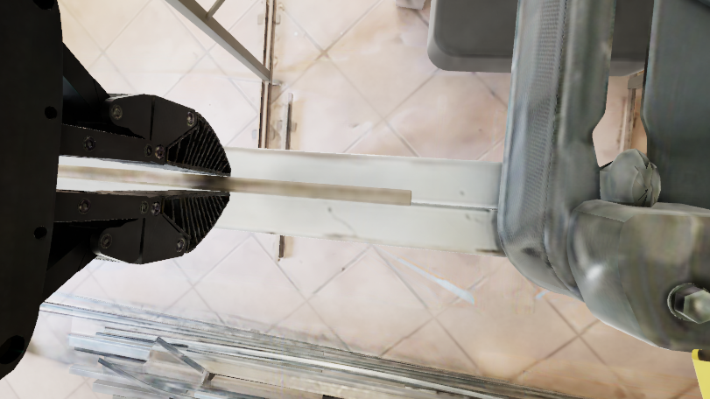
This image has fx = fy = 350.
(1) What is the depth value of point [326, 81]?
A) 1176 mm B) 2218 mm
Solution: A) 1176 mm
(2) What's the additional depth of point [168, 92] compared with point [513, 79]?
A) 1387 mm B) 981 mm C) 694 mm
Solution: B) 981 mm
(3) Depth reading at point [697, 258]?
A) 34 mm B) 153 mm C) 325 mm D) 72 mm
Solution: B) 153 mm
